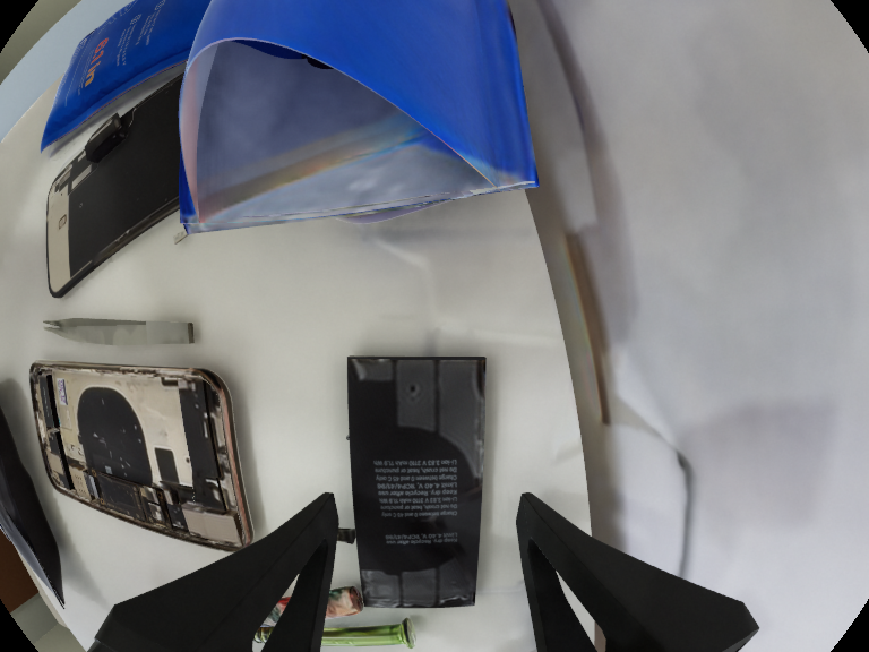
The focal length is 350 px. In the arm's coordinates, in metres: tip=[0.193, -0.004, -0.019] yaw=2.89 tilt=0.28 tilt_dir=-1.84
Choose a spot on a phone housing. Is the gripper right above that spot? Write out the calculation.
Phone housing: at (144, 418)
Going straight down, the gripper lands at: (427, 501)
Error right in the picture ≈ -0.115 m
Error up in the picture ≈ 0.019 m
Picture right, in the arm's axes = (cos(yaw), sin(yaw)) = (cos(2.89), sin(2.89)) = (-0.969, 0.249)
Picture up, in the arm's axes = (-sin(yaw), cos(yaw)) = (-0.249, -0.969)
Move = error right × picture right + error up × picture up = -0.115 × (-0.969, 0.249) + 0.019 × (-0.249, -0.969) = (0.107, -0.047) m
New position = tip + move = (0.193, -0.004) + (0.107, -0.047) = (0.300, -0.051) m
Distance to move = √(0.107² + (-0.047)²) = 0.117 m
Lined up (within 0.02 m)? 0.117 ≥ 0.02, so no
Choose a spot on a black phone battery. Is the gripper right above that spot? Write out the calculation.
Black phone battery: at (412, 438)
Going straight down, the gripper lands at: (427, 501)
Error right in the picture ≈ -0.005 m
Error up in the picture ≈ 0.023 m
Picture right, in the arm's axes = (cos(yaw), sin(yaw)) = (cos(2.89), sin(2.89)) = (-0.969, 0.249)
Picture up, in the arm's axes = (-sin(yaw), cos(yaw)) = (-0.249, -0.969)
Move = error right × picture right + error up × picture up = -0.005 × (-0.969, 0.249) + 0.023 × (-0.249, -0.969) = (-0.001, -0.024) m
New position = tip + move = (0.193, -0.004) + (-0.001, -0.024) = (0.192, -0.028) m
Distance to move = √((-0.001)² + (-0.024)²) = 0.024 m
Lined up (within 0.02 m)? 0.024 ≥ 0.02, so no
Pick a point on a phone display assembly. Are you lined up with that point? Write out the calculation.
Phone display assembly: at (100, 217)
Going straight down, the gripper lands at: (427, 501)
Error right in the picture ≈ -0.149 m
Error up in the picture ≈ 0.105 m
Picture right, in the arm's axes = (cos(yaw), sin(yaw)) = (cos(2.89), sin(2.89)) = (-0.969, 0.249)
Picture up, in the arm's axes = (-sin(yaw), cos(yaw)) = (-0.249, -0.969)
Move = error right × picture right + error up × picture up = -0.149 × (-0.969, 0.249) + 0.105 × (-0.249, -0.969) = (0.118, -0.139) m
New position = tip + move = (0.193, -0.004) + (0.118, -0.139) = (0.311, -0.143) m
Distance to move = √(0.118² + (-0.139)²) = 0.182 m
Lined up (within 0.02 m)? 0.182 ≥ 0.02, so no
